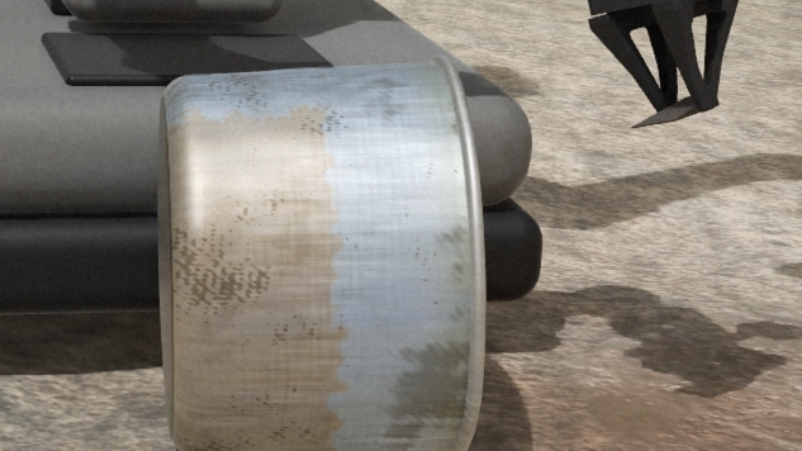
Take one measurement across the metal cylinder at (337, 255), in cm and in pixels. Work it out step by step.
Actual size ≈ 18.7 cm
Endpoints: (158, 261), (485, 251)
Apparent size = √((485 − 158)² + (261 − 251)²) = 327 px
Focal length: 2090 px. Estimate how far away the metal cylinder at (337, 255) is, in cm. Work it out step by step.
Distance = focal length × actual size ÷ apparent size = 2090 × 18.7 ÷ 327 = 119.5 cm
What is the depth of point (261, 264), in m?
1.175
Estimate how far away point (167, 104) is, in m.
1.244
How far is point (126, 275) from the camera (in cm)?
141.6
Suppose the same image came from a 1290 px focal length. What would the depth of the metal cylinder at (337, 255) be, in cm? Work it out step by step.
Distance = focal length × actual size ÷ apparent size = 1290 × 18.7 ÷ 327 = 73.8 cm
